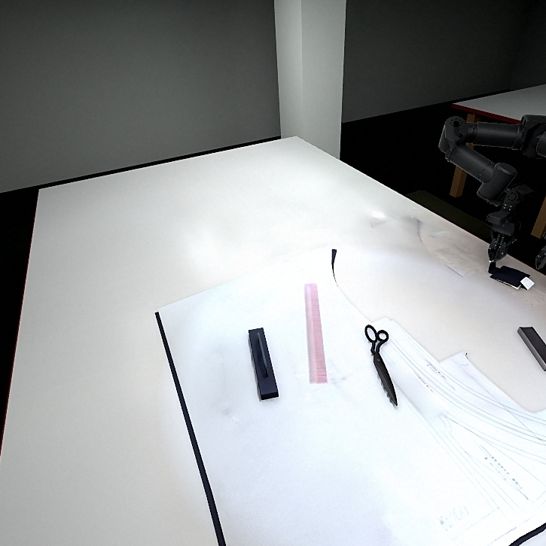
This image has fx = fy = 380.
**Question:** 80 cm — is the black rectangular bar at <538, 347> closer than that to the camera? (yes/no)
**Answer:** No

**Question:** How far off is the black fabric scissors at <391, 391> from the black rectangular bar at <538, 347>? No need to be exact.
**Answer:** Estimated: 48 cm.

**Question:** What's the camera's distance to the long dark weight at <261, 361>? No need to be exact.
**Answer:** 114 cm.

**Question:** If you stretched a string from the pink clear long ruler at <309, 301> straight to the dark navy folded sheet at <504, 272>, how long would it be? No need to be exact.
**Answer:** Somewhere around 75 cm.

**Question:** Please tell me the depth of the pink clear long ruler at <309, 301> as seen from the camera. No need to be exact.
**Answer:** Estimated at 137 cm.

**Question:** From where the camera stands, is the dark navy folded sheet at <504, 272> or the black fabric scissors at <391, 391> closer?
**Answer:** The black fabric scissors, I think.

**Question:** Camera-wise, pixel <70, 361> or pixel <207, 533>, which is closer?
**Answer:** It's pixel <207, 533>.

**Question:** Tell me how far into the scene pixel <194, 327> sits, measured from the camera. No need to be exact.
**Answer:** Looks like 131 cm.

